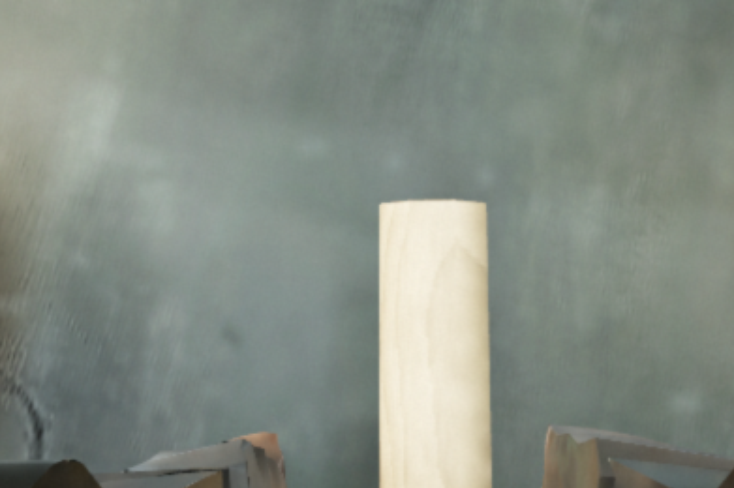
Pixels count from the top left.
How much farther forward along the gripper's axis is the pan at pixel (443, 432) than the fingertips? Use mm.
7
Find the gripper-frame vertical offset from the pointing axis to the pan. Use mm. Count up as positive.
5
